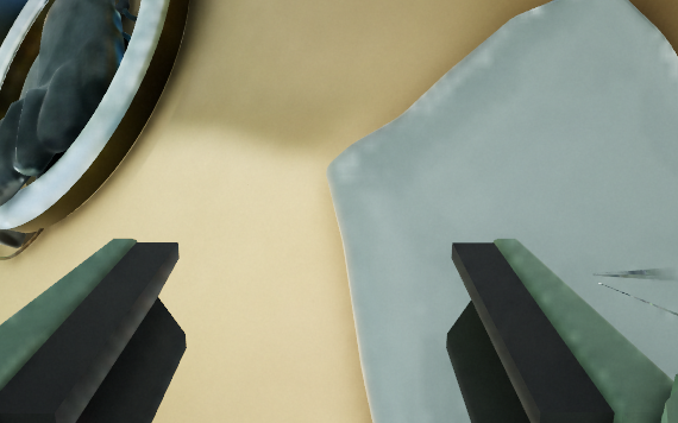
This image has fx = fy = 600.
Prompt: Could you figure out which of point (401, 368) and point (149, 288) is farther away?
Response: Point (401, 368).

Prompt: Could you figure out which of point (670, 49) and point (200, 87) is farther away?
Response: Point (200, 87).

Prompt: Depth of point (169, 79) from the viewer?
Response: 37.8 cm.

